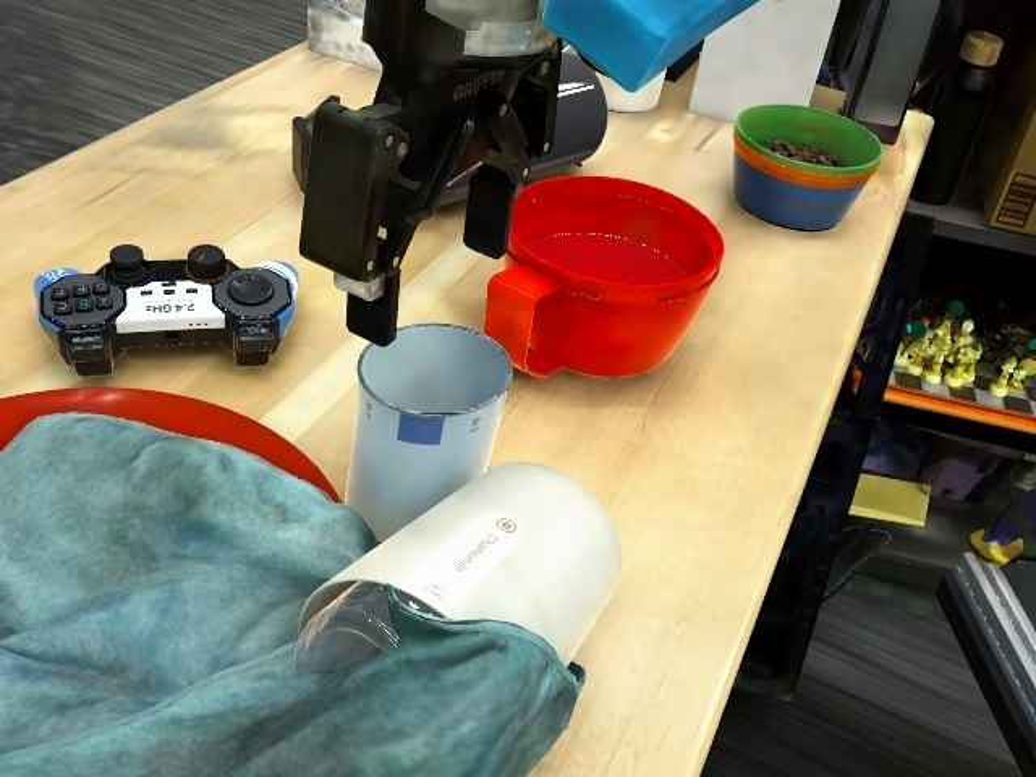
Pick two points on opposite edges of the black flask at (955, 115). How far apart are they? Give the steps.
Actual size: about 23.8 cm
Edges: (921, 203), (988, 32)
Apparent size = sqrt((988 - 921)^2 + (203 - 32)^2) = 184 px
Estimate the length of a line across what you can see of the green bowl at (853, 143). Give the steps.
Actual size: about 11.9 cm
Edges: (735, 121), (881, 157)
Apparent size = sqrt((881 - 735)^2 + (157 - 121)^2) = 150 px
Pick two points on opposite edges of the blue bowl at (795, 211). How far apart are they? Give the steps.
Actual size: about 9.7 cm
Edges: (731, 179), (849, 211)
Apparent size = sqrt((849 - 731)^2 + (211 - 179)^2) = 122 px
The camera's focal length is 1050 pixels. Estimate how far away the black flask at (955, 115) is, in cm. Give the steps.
Distance = focal length * actual size / apparent size = 1050 * 23.8 / 184 = 135.8 cm
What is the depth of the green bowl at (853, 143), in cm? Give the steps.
Distance = focal length * actual size / apparent size = 1050 * 11.9 / 150 = 83.3 cm
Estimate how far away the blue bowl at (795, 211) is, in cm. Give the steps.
Distance = focal length * actual size / apparent size = 1050 * 9.7 / 122 = 83.5 cm
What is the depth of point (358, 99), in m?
0.95
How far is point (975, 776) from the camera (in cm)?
163.9
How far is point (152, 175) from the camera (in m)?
0.79
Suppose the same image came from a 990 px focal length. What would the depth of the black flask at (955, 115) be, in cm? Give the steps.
Distance = focal length * actual size / apparent size = 990 * 23.8 / 184 = 128.1 cm
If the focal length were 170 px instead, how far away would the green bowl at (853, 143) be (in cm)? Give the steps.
Distance = focal length * actual size / apparent size = 170 * 11.9 / 150 = 13.5 cm
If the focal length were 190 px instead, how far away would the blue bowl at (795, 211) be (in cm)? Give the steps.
Distance = focal length * actual size / apparent size = 190 * 9.7 / 122 = 15.1 cm
